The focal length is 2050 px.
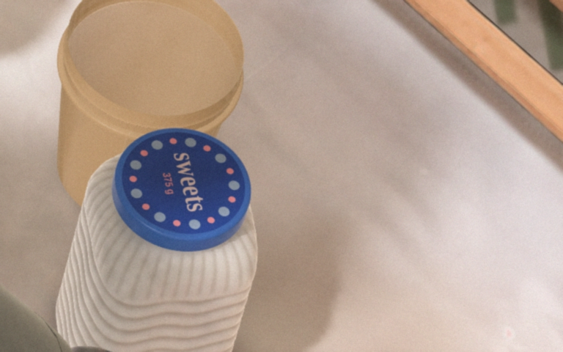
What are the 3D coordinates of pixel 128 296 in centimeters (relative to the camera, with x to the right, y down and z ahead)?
(-9.7, 7.6, 129.8)

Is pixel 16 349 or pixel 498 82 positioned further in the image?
pixel 498 82

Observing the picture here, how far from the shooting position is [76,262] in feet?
4.498

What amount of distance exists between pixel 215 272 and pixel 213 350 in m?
0.096

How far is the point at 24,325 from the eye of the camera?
2.644 feet

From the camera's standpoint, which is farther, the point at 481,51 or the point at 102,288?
the point at 481,51

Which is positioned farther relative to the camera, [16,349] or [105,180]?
[105,180]

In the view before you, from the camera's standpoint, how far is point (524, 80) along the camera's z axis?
1.480 meters

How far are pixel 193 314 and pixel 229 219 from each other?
3.24 inches

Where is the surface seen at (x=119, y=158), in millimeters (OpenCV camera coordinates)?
(-105, -12, 1321)

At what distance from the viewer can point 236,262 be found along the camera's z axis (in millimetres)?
1302

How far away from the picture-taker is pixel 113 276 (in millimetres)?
1293

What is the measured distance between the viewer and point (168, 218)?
127.5 cm

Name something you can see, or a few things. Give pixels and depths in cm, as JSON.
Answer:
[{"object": "blue jar lid", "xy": [175, 170], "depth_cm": 129.8}]

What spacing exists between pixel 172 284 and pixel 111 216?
0.058 meters

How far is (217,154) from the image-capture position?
1.313 meters

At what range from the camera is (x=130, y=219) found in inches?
50.20

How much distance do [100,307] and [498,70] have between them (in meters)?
0.354
